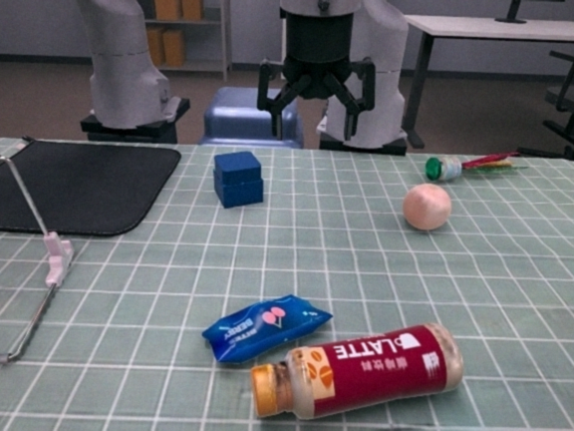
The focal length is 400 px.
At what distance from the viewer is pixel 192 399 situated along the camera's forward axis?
339 mm

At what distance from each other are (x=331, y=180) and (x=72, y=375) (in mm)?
478

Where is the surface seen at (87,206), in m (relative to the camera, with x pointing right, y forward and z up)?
(-0.294, 0.578, 0.014)

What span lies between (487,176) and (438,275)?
1.090 ft

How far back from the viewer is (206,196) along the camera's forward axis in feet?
2.053

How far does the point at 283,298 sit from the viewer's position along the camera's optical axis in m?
0.412

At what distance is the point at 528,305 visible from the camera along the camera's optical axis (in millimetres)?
452

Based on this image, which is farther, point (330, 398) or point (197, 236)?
point (197, 236)

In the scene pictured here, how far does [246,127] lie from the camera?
910mm

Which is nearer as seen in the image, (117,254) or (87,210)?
(117,254)

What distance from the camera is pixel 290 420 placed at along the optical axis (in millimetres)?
328

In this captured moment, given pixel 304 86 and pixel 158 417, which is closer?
pixel 158 417

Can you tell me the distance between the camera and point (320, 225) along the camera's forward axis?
0.569 metres

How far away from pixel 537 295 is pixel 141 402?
44.2 centimetres

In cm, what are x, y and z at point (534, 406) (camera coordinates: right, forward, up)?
(21.6, 34.9, -16.7)

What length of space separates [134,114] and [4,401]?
1.974 ft

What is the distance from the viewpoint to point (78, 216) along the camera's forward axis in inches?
21.78
